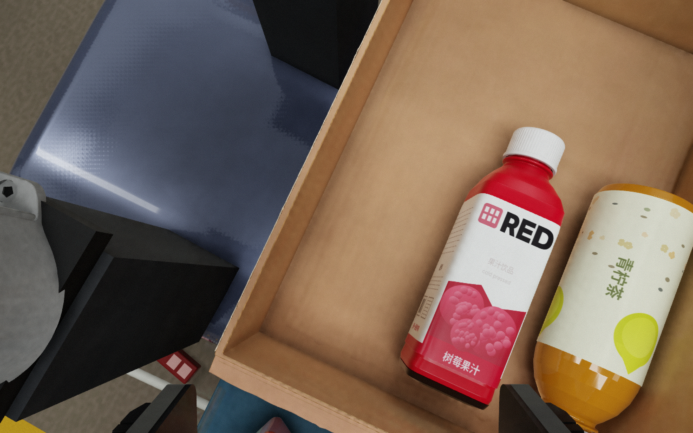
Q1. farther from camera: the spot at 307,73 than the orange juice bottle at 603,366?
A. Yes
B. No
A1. A

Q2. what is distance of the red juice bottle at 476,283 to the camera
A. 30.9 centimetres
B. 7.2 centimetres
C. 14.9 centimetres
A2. A

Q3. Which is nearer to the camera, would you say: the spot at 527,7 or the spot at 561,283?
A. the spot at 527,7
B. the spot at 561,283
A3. B

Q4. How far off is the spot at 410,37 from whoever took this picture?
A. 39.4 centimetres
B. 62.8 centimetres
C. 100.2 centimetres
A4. A

